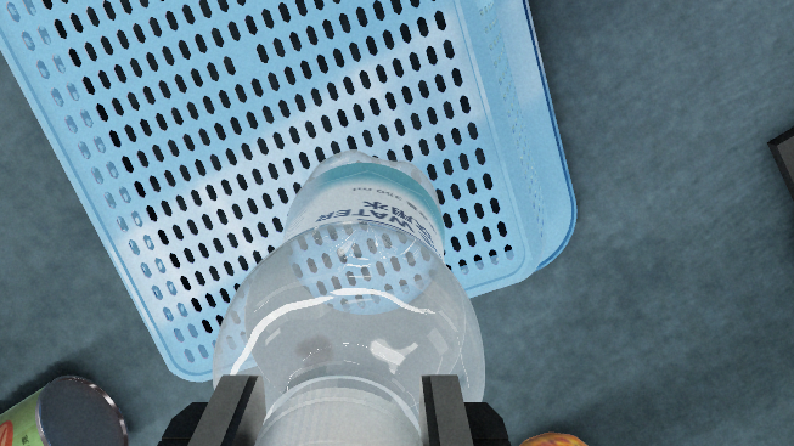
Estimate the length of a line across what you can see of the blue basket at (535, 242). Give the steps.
Physical size ≈ 25.2 cm
Edge pixels: (76, 193), (547, 81)
Size in pixels = √((547 − 76)² + (193 − 81)²) = 484 px
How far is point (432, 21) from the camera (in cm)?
26.3
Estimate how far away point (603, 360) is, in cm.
43.1
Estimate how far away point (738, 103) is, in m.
0.372
